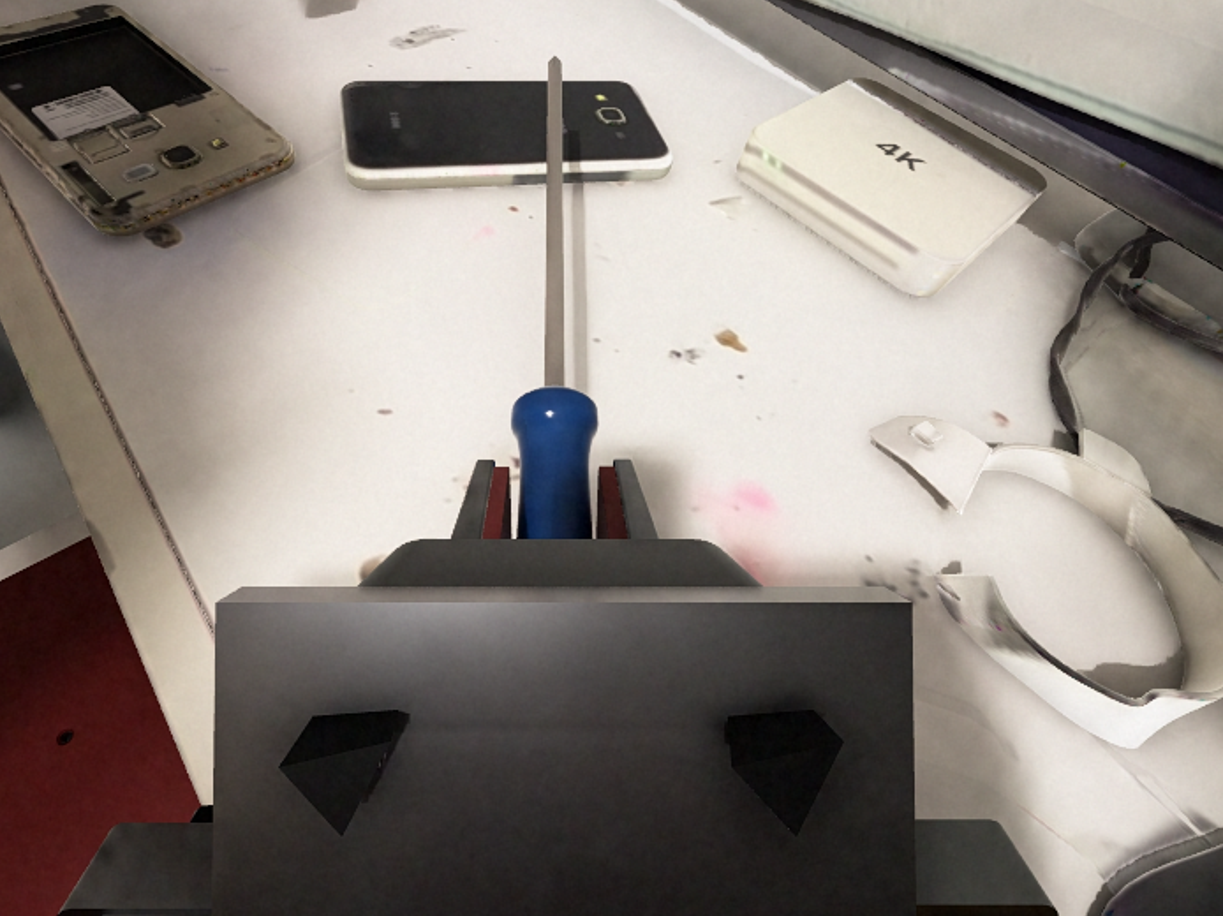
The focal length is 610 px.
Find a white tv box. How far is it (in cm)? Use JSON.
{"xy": [878, 148], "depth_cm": 27.6}
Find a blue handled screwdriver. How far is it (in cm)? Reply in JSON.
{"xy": [559, 467], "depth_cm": 12.3}
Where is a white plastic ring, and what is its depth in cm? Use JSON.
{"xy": [970, 601], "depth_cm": 16.7}
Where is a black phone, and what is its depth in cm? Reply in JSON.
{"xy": [388, 147], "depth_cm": 25.2}
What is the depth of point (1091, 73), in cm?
22.5
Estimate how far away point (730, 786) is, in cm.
2.3
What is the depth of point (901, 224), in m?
0.244
